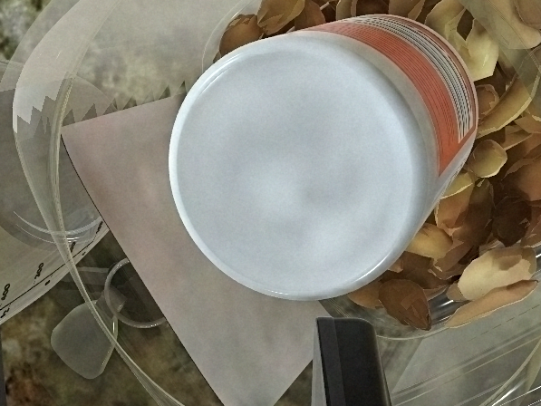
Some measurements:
**How far is the white bottle @ 301,117 from where the picture was taken?**
18.8 cm from the camera.

**Distance of the spot at 375,57 from camera < 40 cm? (Y/N)**
Y

**Please identify which of the nut @ 487,159 and the spot at 261,132 is nearest the camera.**
The spot at 261,132 is closer to the camera.

**Next, the distance between the white bottle @ 301,117 and the nut @ 487,159.**
10.9 cm or so.

**Which of the spot at 485,194 and the spot at 375,270 is at the greater distance from the camera?**
My answer is the spot at 485,194.

**Quick one: depth of the spot at 255,260?**
The camera is 19.6 cm from the spot at 255,260.

**How far from the camera would you say the spot at 402,37 is?**
Looks like 22.0 cm.

